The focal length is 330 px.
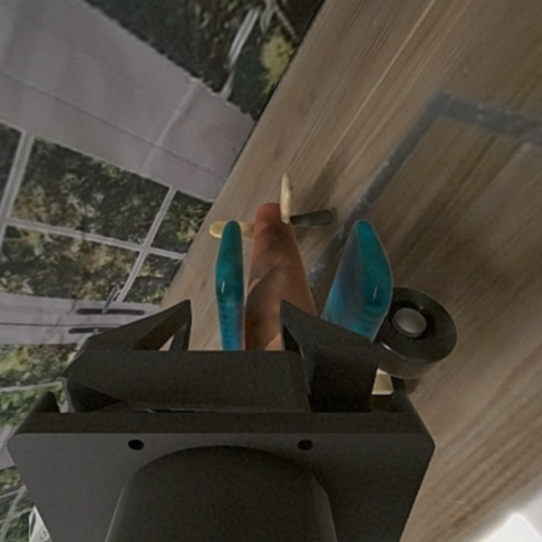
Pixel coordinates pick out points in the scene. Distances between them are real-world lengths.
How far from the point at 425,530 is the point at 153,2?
0.590m

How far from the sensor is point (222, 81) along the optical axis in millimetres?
450

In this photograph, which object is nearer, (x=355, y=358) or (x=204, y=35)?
(x=355, y=358)

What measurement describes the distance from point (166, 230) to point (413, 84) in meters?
0.405

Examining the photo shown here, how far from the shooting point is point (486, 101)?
313 millimetres

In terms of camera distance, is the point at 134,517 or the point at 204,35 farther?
the point at 204,35

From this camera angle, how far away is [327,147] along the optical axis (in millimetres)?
426

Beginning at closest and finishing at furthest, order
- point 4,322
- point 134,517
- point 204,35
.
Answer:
point 134,517
point 204,35
point 4,322

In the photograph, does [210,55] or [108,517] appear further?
[210,55]

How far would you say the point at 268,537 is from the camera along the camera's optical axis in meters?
0.063

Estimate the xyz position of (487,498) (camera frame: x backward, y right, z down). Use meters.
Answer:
(-0.268, 0.165, 0.174)

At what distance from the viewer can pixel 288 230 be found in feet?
1.142

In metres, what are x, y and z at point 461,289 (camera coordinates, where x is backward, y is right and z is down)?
(-0.302, 0.165, 0.015)

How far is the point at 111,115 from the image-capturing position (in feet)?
1.340

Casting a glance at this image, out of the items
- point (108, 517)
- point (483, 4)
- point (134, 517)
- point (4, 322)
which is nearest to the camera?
point (134, 517)

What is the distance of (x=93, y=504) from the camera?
0.085m

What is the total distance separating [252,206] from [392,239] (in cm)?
22.8

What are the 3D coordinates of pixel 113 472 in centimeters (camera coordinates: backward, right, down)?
(-8.0, -4.0, 5.0)

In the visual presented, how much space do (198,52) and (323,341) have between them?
44.5 centimetres

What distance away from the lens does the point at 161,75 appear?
1.340ft

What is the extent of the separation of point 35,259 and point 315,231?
396 millimetres

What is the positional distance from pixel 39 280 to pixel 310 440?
0.530 meters

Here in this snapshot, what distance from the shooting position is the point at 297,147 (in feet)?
1.510
